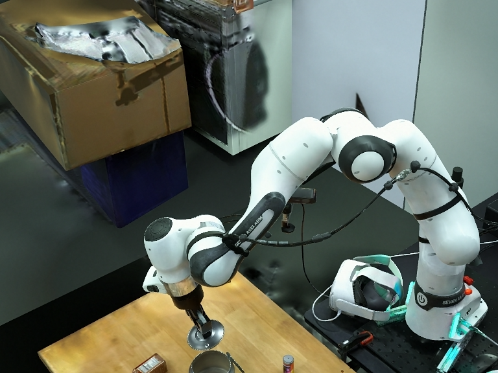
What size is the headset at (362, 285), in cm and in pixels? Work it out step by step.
Physical span ≈ 18.7 cm
Edges: (333, 282), (403, 290)
Span in the image = sqrt((403 - 333)^2 + (290 - 282)^2) = 70 px
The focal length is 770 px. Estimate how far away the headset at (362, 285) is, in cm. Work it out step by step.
Distance from the camera = focal length * physical span / span in the image = 770 * 18.7 / 70 = 205.7 cm
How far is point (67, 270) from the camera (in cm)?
344.0
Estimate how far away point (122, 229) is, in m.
3.663
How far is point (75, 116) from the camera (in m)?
3.135
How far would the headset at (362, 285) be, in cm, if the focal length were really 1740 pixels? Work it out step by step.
Distance from the camera = focal length * physical span / span in the image = 1740 * 18.7 / 70 = 464.8 cm
